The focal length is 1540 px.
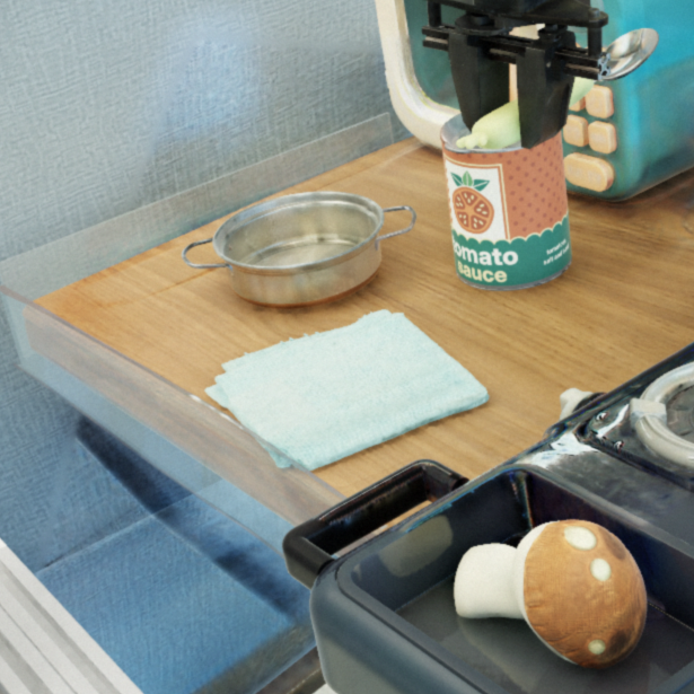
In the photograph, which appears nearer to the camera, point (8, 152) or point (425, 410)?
point (425, 410)

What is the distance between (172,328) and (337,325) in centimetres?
9.6

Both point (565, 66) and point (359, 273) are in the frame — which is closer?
point (565, 66)

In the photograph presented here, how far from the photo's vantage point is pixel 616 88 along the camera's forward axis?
2.836ft

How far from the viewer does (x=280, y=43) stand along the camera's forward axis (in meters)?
1.136

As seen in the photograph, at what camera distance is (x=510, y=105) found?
28.96 inches

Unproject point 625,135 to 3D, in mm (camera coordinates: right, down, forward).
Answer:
(158, -120, 874)

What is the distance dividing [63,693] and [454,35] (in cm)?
34.7

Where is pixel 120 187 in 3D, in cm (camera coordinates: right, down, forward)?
(-15.2, -10.6, 103.3)

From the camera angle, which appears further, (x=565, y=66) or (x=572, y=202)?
(x=572, y=202)

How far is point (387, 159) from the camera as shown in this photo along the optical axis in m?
1.030

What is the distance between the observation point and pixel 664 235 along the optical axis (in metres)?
0.870

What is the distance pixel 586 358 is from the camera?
76.5 centimetres

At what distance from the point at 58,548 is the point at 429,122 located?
1.234 ft

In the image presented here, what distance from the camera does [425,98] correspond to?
102.4 cm

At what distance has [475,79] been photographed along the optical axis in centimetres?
72.7

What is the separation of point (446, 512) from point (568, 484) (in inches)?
1.90
